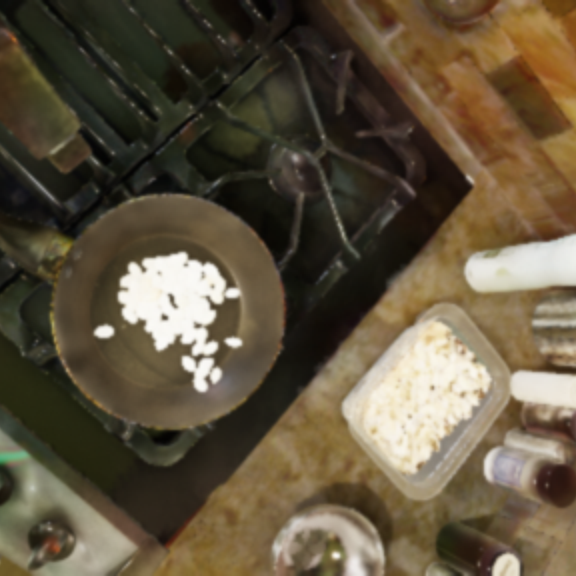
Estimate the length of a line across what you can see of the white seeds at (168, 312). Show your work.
Physical size ≈ 8.6 cm
Endpoints: (164, 347), (176, 254)
Apparent size = √((176 - 164)² + (347 - 254)²) = 94 px
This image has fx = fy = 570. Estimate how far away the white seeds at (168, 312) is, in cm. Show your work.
Distance from the camera = focal length × physical size / apparent size = 570 × 8.6 / 94 = 52.1 cm
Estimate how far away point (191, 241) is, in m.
0.537
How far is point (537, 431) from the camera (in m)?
0.713
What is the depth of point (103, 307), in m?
0.507
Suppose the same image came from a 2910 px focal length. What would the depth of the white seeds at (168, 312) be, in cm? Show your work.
Distance from the camera = focal length × physical size / apparent size = 2910 × 8.6 / 94 = 266.2 cm
